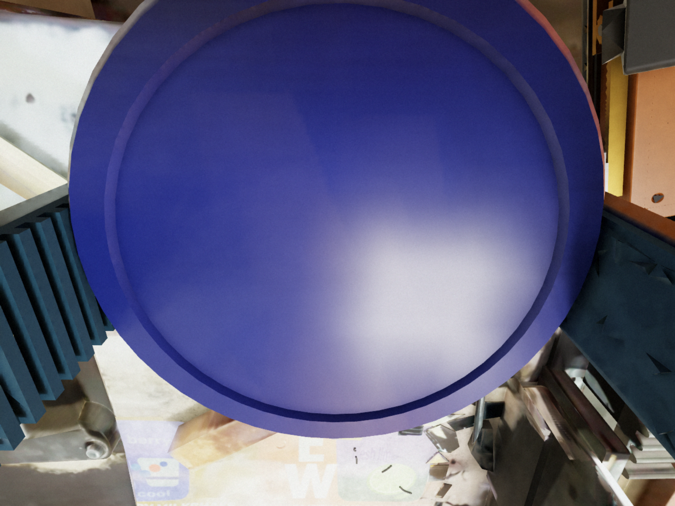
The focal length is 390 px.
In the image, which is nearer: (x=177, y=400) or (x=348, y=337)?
(x=348, y=337)

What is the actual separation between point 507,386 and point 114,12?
1377 mm

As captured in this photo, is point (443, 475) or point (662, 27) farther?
point (443, 475)

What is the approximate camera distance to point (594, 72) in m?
0.169

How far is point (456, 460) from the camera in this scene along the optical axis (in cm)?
47.0

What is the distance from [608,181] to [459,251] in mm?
149

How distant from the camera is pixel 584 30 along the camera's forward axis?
16.5cm

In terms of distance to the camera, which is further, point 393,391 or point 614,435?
point 614,435

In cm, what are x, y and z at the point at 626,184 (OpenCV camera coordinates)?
(12.3, -2.9, 16.4)

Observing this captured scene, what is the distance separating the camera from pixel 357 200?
0.176 feet

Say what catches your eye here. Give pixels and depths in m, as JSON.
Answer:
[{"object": "long dark rod", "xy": [479, 436], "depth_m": 0.435}, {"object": "grey reflective shard", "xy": [439, 431], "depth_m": 0.445}, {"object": "blue jar lid", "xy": [461, 144], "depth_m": 0.051}]

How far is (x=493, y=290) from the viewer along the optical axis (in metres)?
0.061

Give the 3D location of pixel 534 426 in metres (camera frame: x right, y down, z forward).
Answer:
(0.187, 0.164, 0.365)

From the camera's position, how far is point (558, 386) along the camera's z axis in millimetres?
381

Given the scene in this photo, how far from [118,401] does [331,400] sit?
0.438 m

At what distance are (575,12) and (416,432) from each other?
1.318 m

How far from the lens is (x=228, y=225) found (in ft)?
0.182

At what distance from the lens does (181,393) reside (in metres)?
0.414
